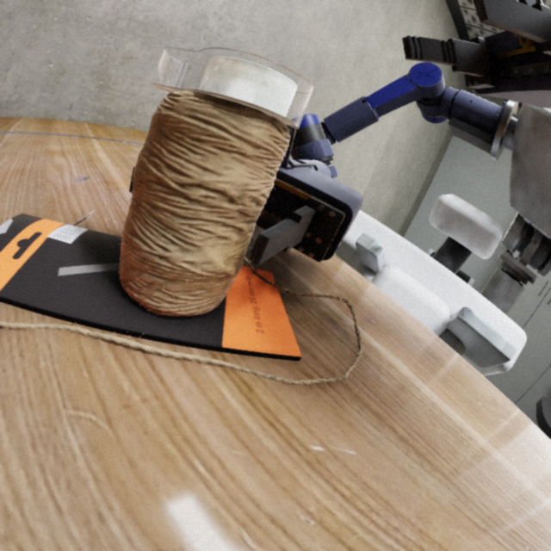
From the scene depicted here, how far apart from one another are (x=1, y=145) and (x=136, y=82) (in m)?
0.462

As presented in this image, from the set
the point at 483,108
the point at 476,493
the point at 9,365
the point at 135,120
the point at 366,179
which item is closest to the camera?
the point at 9,365

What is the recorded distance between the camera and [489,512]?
3.54 inches

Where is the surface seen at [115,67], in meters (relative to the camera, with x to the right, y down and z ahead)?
(-0.406, -0.528, 0.510)

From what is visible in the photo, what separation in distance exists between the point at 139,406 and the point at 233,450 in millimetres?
41

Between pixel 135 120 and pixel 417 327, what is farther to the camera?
pixel 135 120

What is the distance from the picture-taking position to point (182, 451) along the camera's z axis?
8.7cm

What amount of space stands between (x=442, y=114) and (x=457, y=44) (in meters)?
0.564

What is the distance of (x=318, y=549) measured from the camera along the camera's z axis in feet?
0.223

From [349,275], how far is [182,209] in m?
0.233

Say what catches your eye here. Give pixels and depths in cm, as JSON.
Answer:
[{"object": "small white tape roll", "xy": [252, 71], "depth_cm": 8.9}, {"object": "brown twine spool", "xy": [225, 186], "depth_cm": 11.2}]

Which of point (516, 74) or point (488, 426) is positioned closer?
point (516, 74)

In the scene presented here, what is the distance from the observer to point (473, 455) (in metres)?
0.131

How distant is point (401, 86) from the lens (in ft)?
1.697

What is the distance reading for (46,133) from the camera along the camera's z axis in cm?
36.2

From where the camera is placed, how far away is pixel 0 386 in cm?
6.7

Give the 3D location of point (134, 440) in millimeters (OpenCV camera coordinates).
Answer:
(-51, 59, 82)

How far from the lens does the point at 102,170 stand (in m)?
0.293
